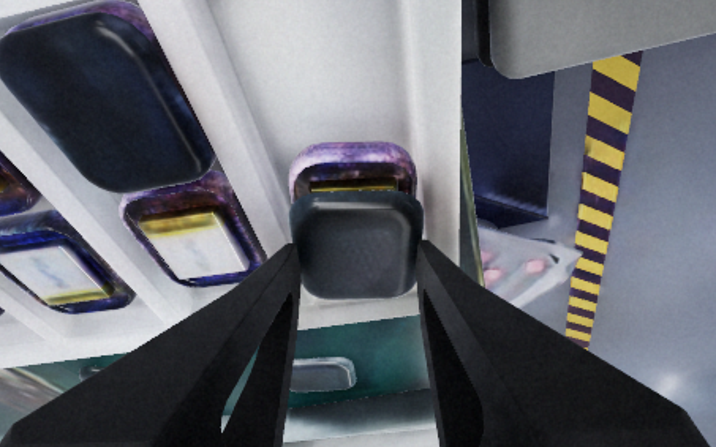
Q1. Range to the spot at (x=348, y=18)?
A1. I'd say 0.096 metres.

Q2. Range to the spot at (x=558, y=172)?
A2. I'd say 0.961 metres.

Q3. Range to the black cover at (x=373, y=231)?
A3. I'd say 0.110 metres.

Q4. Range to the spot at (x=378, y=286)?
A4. I'd say 0.127 metres.

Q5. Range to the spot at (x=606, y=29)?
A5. I'd say 0.553 metres.

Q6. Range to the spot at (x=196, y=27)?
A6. I'd say 0.088 metres.

